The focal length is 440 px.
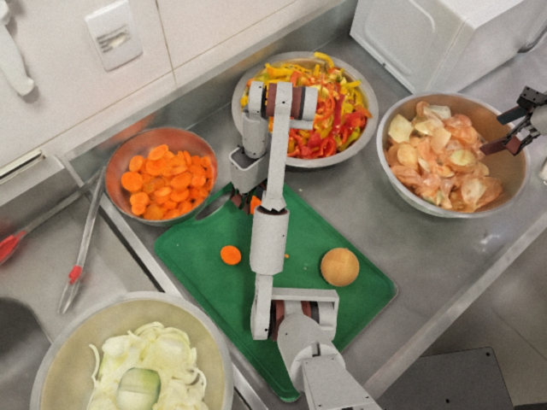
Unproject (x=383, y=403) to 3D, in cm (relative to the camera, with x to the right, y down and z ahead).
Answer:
(31.4, 56.9, 126.2)

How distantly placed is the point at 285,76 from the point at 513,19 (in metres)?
0.510

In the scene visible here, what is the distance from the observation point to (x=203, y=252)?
0.913 metres

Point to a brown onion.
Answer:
(335,266)

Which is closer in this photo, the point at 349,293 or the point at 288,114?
the point at 288,114

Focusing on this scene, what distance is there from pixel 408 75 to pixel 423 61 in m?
0.066

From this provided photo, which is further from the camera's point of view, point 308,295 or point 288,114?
point 308,295

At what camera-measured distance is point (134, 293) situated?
753mm

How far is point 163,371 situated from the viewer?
745mm

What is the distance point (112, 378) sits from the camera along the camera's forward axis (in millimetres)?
733

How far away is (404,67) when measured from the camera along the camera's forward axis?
1.084 m

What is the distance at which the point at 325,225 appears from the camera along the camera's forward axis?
949 mm

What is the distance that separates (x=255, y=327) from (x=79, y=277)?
384mm

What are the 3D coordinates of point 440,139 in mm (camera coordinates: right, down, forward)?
(348, -136, 917)

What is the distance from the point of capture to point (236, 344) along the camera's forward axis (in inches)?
32.69

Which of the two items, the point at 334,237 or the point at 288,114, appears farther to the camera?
the point at 334,237

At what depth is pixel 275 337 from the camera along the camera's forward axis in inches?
27.22

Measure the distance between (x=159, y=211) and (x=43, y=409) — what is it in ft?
1.311
